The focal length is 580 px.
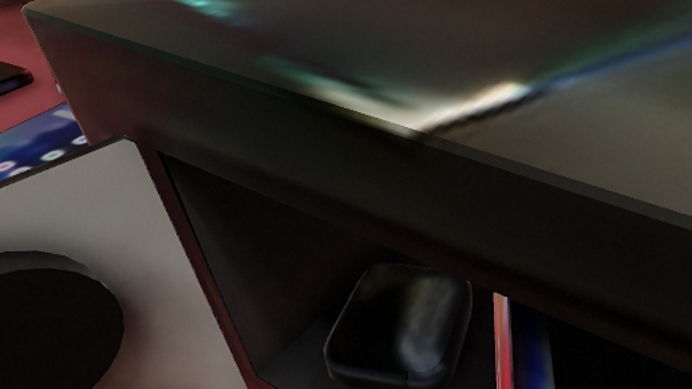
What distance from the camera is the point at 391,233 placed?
0.355 ft

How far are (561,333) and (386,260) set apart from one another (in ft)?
0.262

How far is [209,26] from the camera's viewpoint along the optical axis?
0.452 ft

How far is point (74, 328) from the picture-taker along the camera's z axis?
0.153m

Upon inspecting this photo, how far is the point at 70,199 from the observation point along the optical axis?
150 millimetres

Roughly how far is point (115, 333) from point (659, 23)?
0.485ft

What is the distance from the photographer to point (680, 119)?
82 millimetres

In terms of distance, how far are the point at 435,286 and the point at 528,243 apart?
0.403ft

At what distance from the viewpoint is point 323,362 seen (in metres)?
0.207

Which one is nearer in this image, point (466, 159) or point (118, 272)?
point (466, 159)

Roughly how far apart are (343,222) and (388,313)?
9.1 cm

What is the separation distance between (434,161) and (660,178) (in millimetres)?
34

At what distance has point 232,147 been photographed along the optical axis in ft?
0.426

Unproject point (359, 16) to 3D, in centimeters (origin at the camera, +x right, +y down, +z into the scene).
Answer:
(0.4, -4.0, 13.3)

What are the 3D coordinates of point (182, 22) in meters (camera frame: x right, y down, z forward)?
(-0.034, -0.038, 0.142)

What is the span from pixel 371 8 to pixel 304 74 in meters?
0.035

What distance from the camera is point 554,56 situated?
0.105 m

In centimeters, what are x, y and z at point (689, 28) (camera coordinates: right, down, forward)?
(7.1, -3.5, 10.9)

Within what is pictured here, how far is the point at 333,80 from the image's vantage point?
0.355 feet
